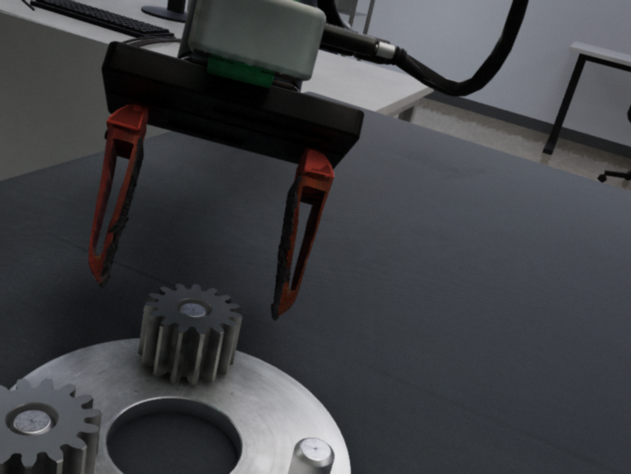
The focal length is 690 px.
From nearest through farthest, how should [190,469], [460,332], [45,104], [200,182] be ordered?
[190,469] → [460,332] → [200,182] → [45,104]

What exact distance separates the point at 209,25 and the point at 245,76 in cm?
5.7

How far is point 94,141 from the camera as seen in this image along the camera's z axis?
1.385 meters

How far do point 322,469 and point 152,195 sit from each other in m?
0.304

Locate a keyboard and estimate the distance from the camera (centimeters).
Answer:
(70,11), 176.0 centimeters

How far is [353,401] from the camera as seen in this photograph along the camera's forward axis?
1.051ft

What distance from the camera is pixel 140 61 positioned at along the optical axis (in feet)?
0.903

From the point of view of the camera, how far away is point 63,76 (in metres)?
1.355

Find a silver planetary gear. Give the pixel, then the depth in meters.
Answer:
(177, 332), 0.282 meters

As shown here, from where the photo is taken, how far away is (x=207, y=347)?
29.2 centimetres

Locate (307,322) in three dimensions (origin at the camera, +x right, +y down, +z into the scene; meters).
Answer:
(-0.004, 0.047, 0.377)

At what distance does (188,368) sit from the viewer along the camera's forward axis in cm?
29.3

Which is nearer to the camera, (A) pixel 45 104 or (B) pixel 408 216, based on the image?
(B) pixel 408 216

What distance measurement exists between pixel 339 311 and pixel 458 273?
12.2cm

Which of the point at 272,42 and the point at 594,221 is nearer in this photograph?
the point at 272,42

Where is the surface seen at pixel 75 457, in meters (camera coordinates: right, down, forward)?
(-0.074, 0.068, 0.213)

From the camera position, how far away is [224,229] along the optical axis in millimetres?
464

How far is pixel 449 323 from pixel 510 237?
0.187m

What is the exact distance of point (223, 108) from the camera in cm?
28.7
